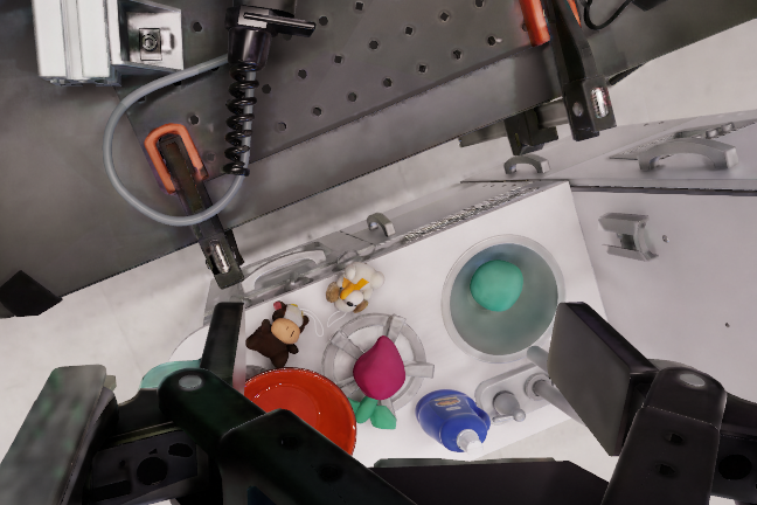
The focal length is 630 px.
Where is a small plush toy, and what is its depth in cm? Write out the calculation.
Pixel: (355, 296)
Edge pixels: (335, 281), (364, 308)
Span in the image = √((364 - 335)² + (308 - 281)²) = 40 px
Real span ≈ 4.7 cm
Distance from the camera = focal length · real span / span in the image = 630 · 4.7 / 40 = 74.0 cm
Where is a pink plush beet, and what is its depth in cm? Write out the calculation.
Pixel: (379, 360)
Edge pixels: (352, 376), (401, 386)
Span in the image = √((401 - 352)² + (386 - 376)²) = 50 px
Real span ≈ 5.8 cm
Distance from the camera = focal length · real span / span in the image = 630 · 5.8 / 50 = 73.1 cm
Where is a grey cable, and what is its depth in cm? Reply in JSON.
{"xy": [224, 59], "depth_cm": 38.5}
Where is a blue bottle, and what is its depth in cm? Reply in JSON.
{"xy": [451, 419], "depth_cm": 71.3}
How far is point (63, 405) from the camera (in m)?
0.10
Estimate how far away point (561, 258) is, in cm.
79.1
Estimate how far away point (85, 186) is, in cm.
40.7
